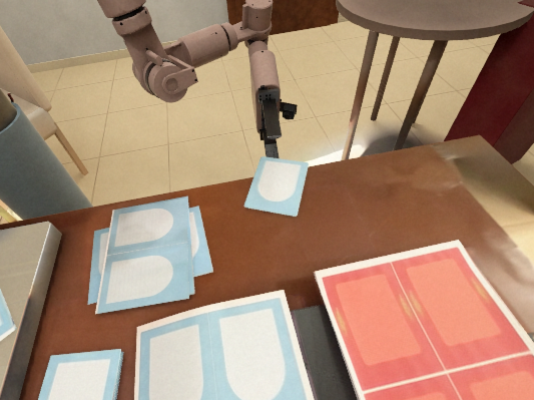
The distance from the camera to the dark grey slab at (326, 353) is 37.5 cm.
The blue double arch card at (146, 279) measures 13.6 cm across.
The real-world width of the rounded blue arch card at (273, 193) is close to 9.8 cm.
